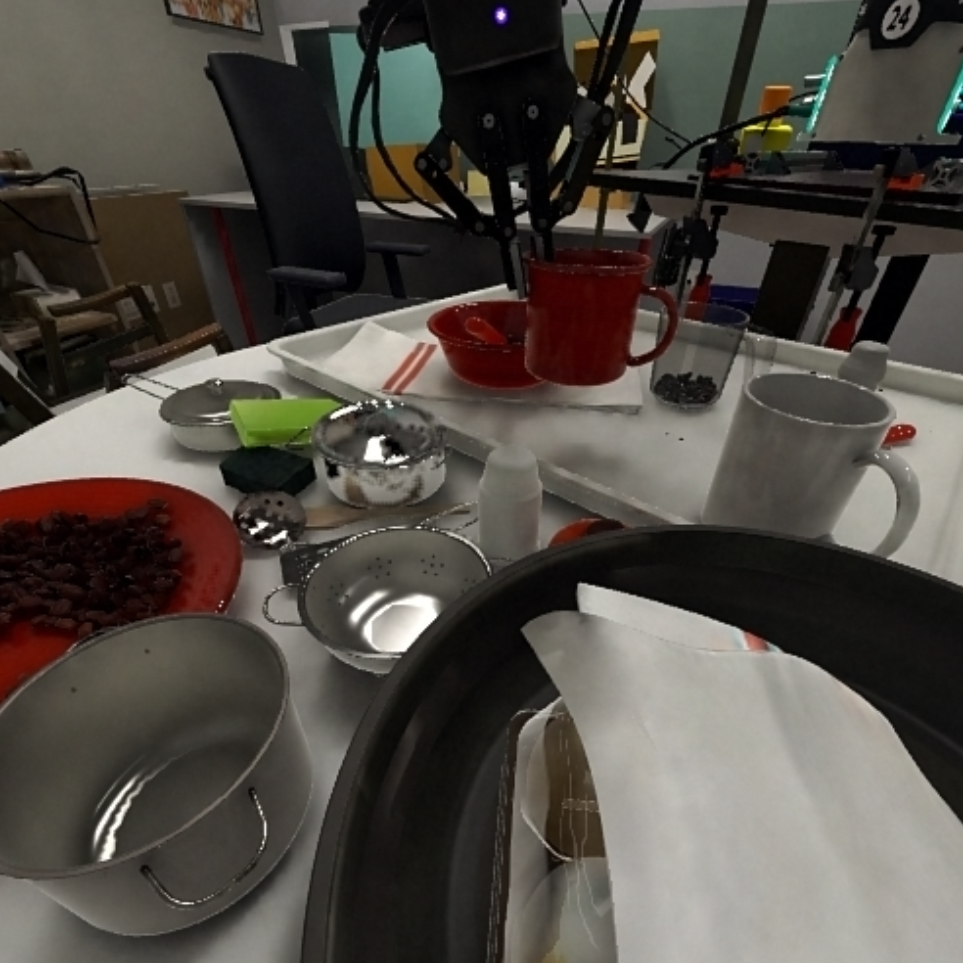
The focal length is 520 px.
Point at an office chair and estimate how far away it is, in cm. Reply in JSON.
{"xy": [294, 173], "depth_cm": 155.8}
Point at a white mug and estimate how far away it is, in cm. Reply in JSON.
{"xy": [807, 468], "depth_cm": 29.0}
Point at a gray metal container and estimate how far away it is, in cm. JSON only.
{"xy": [136, 733], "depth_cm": 22.3}
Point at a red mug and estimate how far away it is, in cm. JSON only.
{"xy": [594, 343], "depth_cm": 36.3}
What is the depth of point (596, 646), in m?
0.122
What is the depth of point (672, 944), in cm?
8.9
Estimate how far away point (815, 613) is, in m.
0.271
